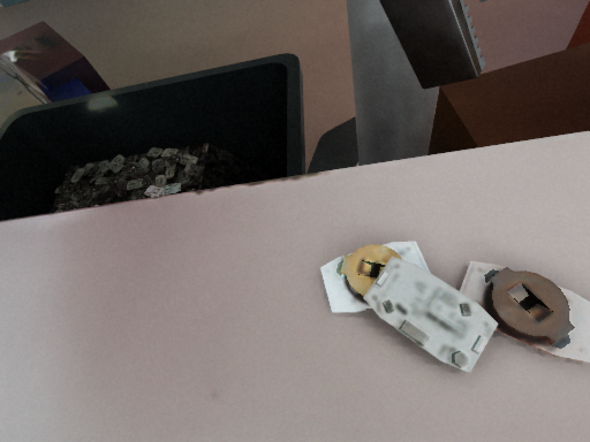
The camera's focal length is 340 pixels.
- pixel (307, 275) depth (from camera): 10.8 centimeters
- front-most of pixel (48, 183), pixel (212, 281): Pixel (212, 281)
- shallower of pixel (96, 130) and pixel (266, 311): Pixel (266, 311)
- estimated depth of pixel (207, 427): 9.1 centimeters
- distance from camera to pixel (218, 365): 9.9 centimeters
